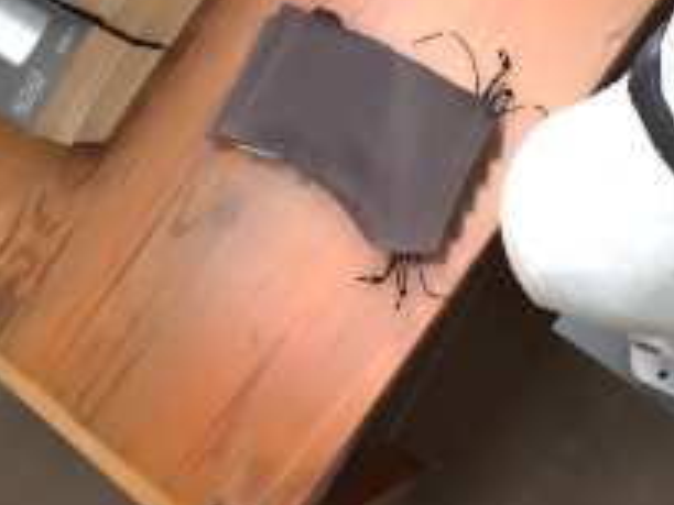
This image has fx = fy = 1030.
(1) Report the depth value at the surface at x=560, y=90. Give it in cm. A rough figure will do. Use a full sentence.
Solution: The surface at x=560, y=90 is at a depth of 83 centimeters.
(2) Report the depth value at the flat pouch at pixel x=275, y=28. Give it in cm. A rough figure will do. Use a full sentence.
Solution: The flat pouch at pixel x=275, y=28 is at a depth of 88 centimeters.
(3) Report the depth value at the surface at x=213, y=179. Give it in cm. A rough figure will do. Use a full sentence.
Solution: The surface at x=213, y=179 is at a depth of 90 centimeters.
(4) Report the depth value at the surface at x=308, y=302. Give it in cm. A rough figure will do. Use a full sentence.
Solution: The surface at x=308, y=302 is at a depth of 87 centimeters.
(5) Report the depth value at the surface at x=282, y=348. Give it in cm. A rough figure will do. Use a full sentence.
Solution: The surface at x=282, y=348 is at a depth of 87 centimeters.
